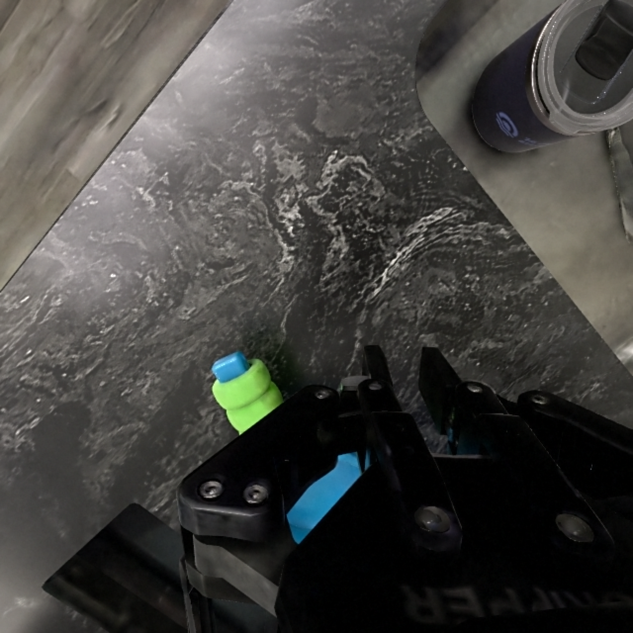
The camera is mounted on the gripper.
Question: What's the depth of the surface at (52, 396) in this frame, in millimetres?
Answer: around 279 millimeters

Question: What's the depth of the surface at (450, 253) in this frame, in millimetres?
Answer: around 242 millimeters

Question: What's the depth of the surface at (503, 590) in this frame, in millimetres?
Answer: around 61 millimeters

